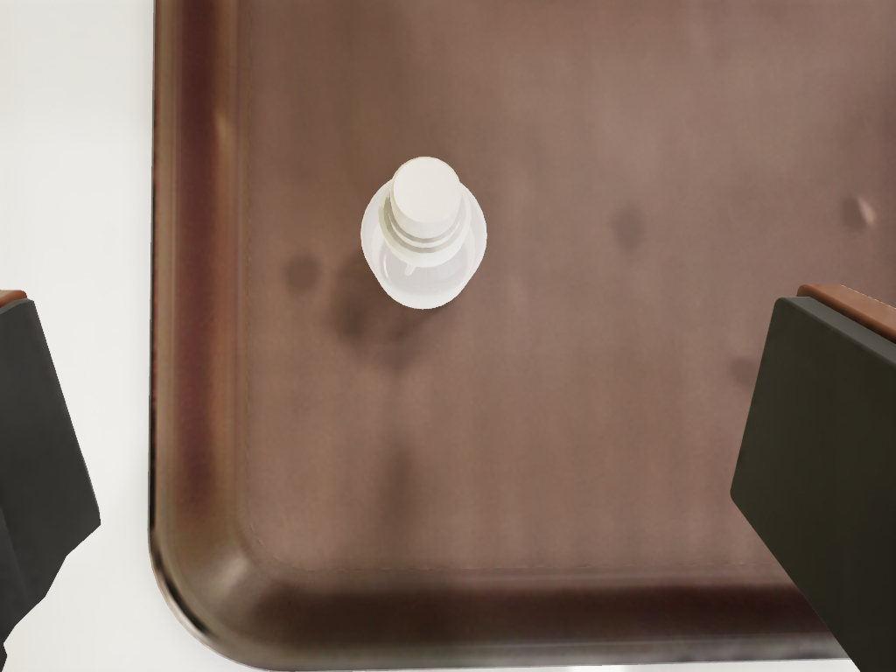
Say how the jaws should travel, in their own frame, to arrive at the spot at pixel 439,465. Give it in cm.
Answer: 0.5 cm right, then 9.5 cm down, then 12.3 cm forward
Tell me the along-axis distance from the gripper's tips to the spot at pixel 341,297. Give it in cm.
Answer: Approx. 14.8 cm
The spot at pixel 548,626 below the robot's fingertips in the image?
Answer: Yes
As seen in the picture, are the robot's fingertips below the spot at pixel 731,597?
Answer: No
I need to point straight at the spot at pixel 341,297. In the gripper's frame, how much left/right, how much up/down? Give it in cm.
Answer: 2.9 cm left, then 3.9 cm down
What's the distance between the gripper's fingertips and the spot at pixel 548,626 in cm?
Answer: Approx. 16.9 cm
